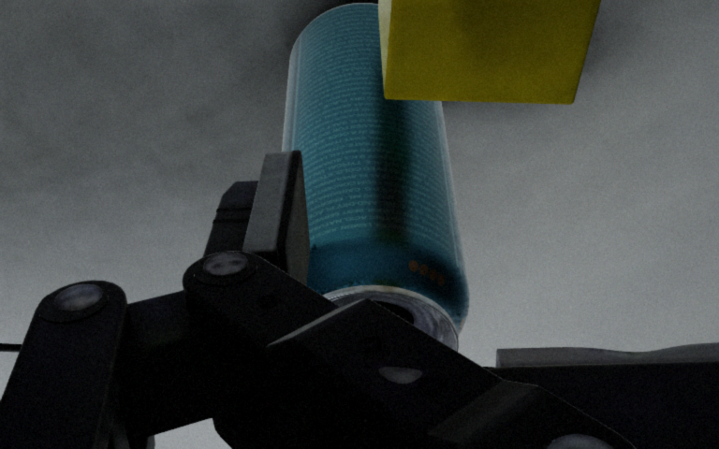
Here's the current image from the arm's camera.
In three-dimensional space, how far apart are the point at column 425, row 321 and the point at column 282, row 51 in millimetres? Write numbers in words. Answer: One hundred seventy-one millimetres
Estimate how far the point at column 423, row 397 lies from the point at column 492, row 166 in the physical scene. Report lengths in millimetres. Write numbers in words. Answer: Three hundred fifty-one millimetres
am i right that the point at column 282, row 51 is further from camera than the point at column 72, row 360
(yes/no) Answer: Yes
Would you say the point at column 423, row 397 lies more than 110 millimetres from where the camera is? (yes/no) Answer: No
Looking at this photo, what's the depth of the point at column 425, row 321 in millimetres? Write numbers in words. Answer: Two hundred fifty-four millimetres
